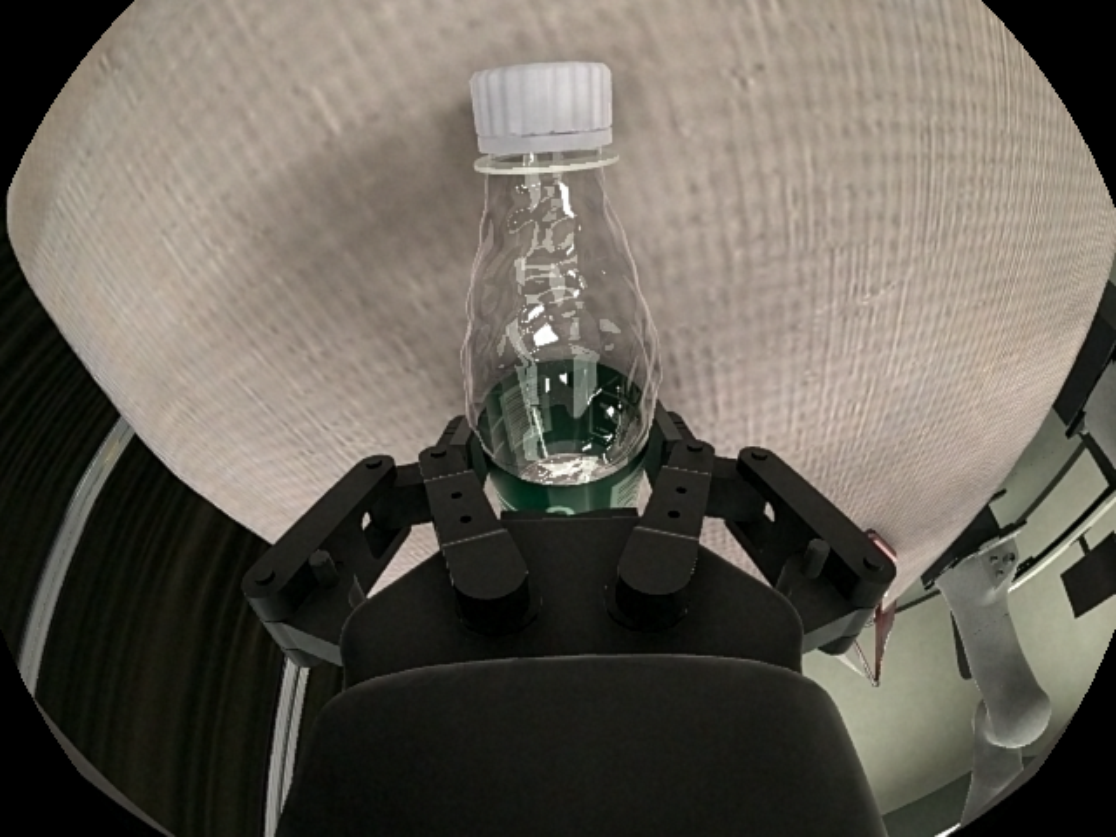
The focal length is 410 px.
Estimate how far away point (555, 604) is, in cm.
6.5
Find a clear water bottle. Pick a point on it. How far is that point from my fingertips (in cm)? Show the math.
Where the fingertips would meet: pixel (565, 426), depth ≈ 15.5 cm
Clear water bottle: pixel (527, 351), depth ≈ 9.0 cm
Ahead = object depth − fingertip depth = 9.0 − 15.5 = -6.5 cm
Right of the fingertips ≈ -1.0 cm
Down from the fingertips ≈ -1.8 cm
Distance = √(ahead² + right² + down²) = √((-6.5)² + (-1.0)² + (-1.8)²) = 6.8 cm
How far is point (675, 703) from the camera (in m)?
0.025
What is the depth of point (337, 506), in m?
0.088
